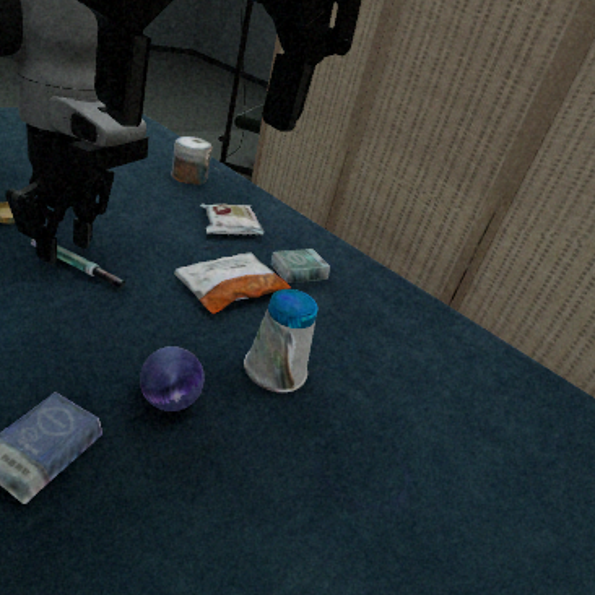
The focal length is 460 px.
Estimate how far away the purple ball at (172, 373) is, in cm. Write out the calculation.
Real size: about 5.7 cm
Opposite edges: (172, 346), (172, 411)
Size in the image = 411 - 346 = 65 px
Depth = focal length * real size / size in the image = 460 * 5.7 / 65 = 40.3 cm
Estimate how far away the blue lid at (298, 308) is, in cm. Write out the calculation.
Real size: about 4.9 cm
Opposite edges: (268, 308), (316, 308)
Size in the image = 316 - 268 = 48 px
Depth = focal length * real size / size in the image = 460 * 4.9 / 48 = 47.0 cm
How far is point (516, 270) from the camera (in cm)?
113.5
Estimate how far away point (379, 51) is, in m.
1.340
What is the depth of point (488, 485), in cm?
44.4
